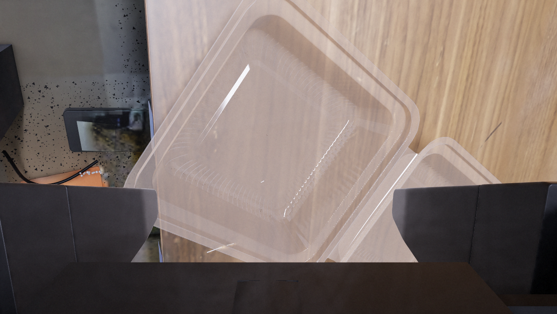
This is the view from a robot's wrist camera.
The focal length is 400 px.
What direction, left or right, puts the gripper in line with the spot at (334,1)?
right

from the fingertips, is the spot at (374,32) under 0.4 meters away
yes

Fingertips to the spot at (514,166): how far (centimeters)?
31.8 centimeters

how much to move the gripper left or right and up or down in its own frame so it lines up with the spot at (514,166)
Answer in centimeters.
22.1 centimeters to the right, then 5.1 centimeters down

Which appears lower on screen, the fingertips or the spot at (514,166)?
the fingertips

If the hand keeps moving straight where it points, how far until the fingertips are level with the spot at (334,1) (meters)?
0.127 meters

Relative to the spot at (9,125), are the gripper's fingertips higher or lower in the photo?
lower

